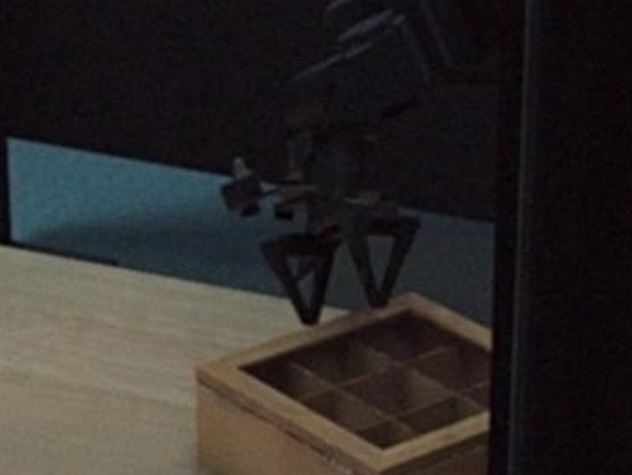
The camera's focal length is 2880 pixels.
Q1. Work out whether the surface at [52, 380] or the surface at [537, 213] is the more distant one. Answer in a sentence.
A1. The surface at [52, 380] is further away.

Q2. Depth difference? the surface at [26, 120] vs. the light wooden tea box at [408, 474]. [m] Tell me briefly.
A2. Just about 2.01 metres.

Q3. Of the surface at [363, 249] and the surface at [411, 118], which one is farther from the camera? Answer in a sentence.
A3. The surface at [411, 118] is further away.

